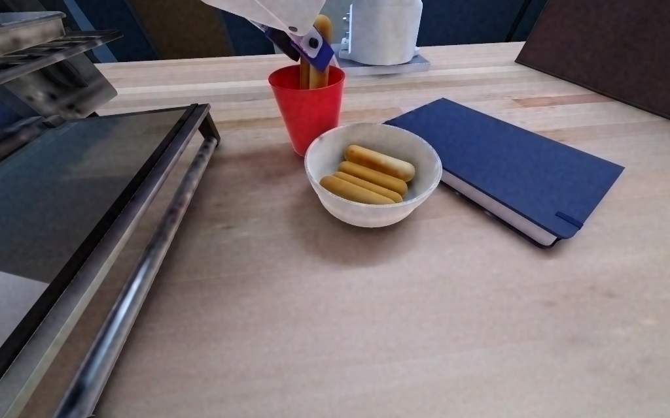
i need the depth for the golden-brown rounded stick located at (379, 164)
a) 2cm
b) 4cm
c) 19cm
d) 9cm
c
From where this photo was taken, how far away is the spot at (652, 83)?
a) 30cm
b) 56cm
a
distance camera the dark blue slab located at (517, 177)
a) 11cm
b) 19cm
b
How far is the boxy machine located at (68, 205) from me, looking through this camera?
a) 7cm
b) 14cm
b
